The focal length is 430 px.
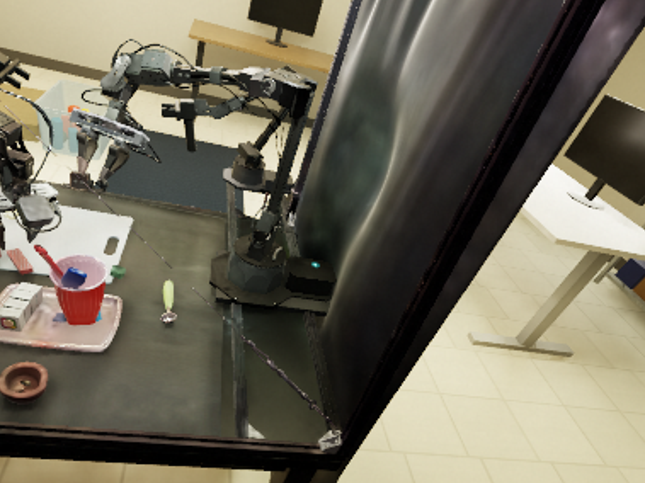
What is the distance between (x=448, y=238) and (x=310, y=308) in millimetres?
526

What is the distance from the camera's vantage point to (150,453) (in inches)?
23.69

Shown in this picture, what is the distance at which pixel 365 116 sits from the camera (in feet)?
3.169

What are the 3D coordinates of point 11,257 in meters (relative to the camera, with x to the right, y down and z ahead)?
(-0.649, 0.038, 0.810)

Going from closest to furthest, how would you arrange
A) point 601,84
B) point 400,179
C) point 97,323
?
point 601,84 → point 400,179 → point 97,323

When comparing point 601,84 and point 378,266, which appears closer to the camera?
point 601,84

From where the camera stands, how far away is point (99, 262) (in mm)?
745

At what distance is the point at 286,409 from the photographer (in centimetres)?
75.6

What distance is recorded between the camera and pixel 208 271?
101.3 centimetres

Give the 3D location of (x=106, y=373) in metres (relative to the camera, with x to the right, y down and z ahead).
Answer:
(-0.383, 0.233, 0.686)

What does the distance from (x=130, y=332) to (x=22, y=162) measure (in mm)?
351

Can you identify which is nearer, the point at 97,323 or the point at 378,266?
the point at 378,266

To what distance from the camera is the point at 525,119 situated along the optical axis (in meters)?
0.443

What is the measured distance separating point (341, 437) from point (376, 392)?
0.129 metres

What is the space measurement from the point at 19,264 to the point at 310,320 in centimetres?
62.1

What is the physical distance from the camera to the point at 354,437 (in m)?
0.670

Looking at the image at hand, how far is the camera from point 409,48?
2.667ft
